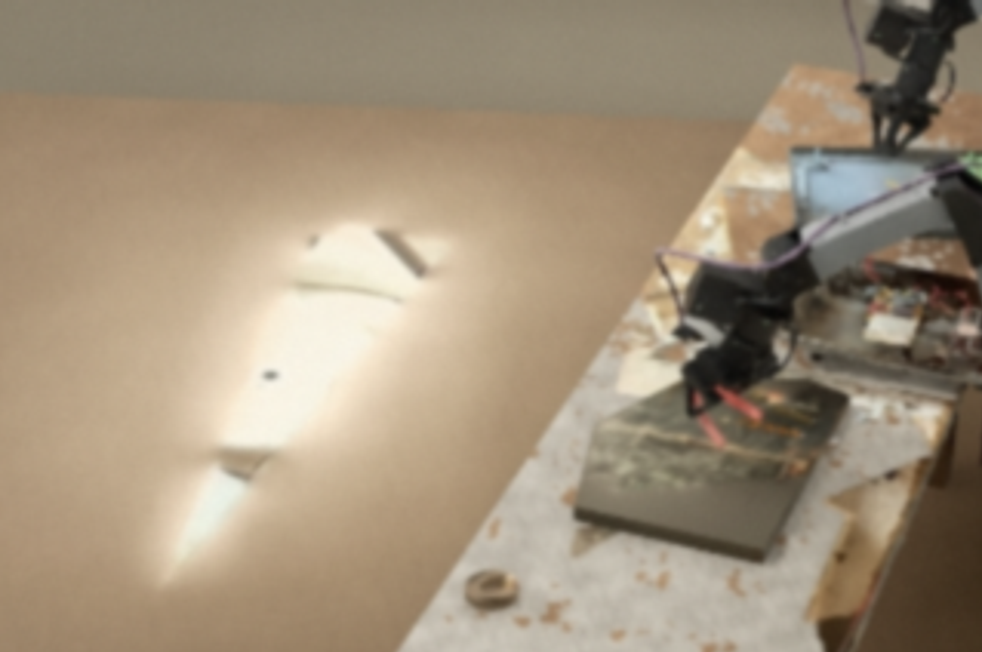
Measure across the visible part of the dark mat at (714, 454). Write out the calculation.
Physical span ≈ 30.7 cm
Endpoints: (594, 426), (809, 477)
Span in pixels = √((809 - 594)² + (477 - 426)²) = 221 px
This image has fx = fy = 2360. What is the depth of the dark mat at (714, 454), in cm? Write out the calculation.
Distance from the camera = focal length · physical span / span in pixels = 2360 · 30.7 / 221 = 327.8 cm
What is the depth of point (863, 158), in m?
3.900
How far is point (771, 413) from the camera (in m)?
3.250
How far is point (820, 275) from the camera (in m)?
2.914
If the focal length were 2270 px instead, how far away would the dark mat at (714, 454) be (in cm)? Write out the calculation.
Distance from the camera = focal length · physical span / span in pixels = 2270 · 30.7 / 221 = 315.3 cm
